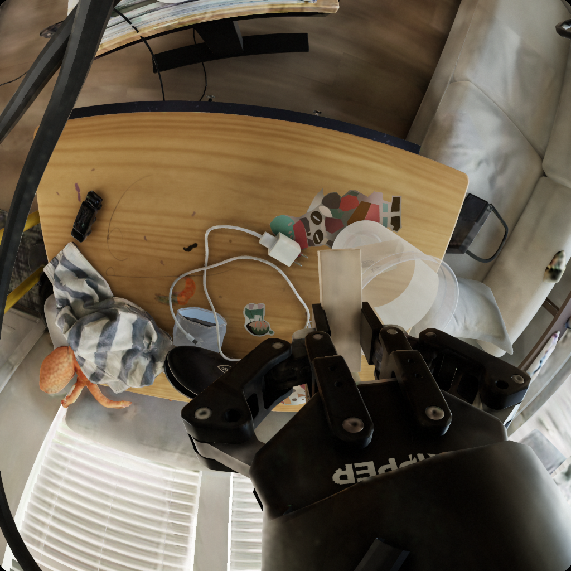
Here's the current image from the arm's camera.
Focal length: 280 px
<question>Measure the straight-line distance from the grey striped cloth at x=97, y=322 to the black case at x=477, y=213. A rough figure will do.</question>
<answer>Just about 111 centimetres.</answer>
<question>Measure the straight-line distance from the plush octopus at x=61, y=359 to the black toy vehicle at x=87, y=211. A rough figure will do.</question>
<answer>Just about 98 centimetres.</answer>
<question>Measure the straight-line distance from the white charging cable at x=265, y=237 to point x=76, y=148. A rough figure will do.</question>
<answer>Just about 28 centimetres.</answer>
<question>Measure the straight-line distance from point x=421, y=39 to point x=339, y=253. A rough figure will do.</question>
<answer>Just about 145 centimetres.</answer>
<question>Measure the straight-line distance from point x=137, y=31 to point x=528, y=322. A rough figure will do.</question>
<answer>Just about 170 centimetres.</answer>
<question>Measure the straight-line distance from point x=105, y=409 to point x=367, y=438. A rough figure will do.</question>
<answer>Just about 135 centimetres.</answer>
